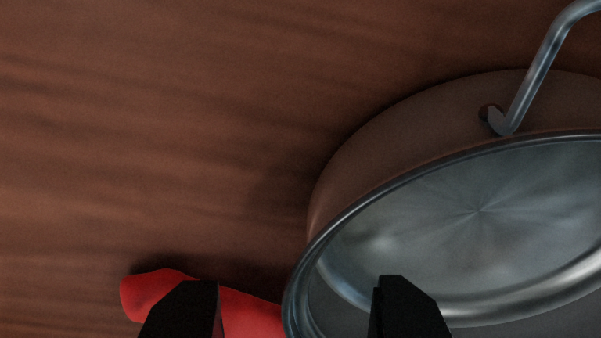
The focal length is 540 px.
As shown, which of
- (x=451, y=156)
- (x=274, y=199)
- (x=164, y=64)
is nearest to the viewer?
(x=451, y=156)

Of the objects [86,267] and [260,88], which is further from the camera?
[86,267]

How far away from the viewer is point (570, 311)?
0.506ft

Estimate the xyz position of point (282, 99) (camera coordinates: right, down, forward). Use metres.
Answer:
(-0.004, -0.015, 0.117)

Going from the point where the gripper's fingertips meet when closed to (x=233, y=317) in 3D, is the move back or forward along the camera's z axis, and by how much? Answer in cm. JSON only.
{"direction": "forward", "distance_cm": 2.8}

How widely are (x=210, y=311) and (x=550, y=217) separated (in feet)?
0.299

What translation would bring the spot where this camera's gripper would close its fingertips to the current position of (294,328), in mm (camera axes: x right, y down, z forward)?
(0, 5, 4)

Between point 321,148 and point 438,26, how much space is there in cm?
3.8

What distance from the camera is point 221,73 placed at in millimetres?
112

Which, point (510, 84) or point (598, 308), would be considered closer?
point (510, 84)

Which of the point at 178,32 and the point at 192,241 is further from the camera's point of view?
the point at 192,241

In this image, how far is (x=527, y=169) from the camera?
0.130 m

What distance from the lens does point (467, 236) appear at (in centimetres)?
14.7

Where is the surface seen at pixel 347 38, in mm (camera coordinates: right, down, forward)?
(9, -26, 107)

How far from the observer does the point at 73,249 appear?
0.496ft

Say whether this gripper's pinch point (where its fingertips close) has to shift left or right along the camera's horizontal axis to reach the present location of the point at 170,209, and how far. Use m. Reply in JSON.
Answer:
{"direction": "left", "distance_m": 0.032}

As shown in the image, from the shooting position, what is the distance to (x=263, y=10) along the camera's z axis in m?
0.103

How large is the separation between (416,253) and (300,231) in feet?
0.109

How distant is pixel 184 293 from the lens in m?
0.112

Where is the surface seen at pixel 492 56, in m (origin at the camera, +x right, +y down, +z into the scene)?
(0.039, -0.023, 0.110)

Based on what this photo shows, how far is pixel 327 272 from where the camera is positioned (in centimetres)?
15.0

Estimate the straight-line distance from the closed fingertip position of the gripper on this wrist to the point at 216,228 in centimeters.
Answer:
3.6

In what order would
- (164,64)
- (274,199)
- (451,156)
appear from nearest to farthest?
(451,156) → (164,64) → (274,199)

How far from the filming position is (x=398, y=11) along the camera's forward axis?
10.3cm

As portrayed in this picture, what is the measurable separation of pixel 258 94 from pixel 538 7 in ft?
0.189

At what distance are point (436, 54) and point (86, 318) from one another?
0.447 ft
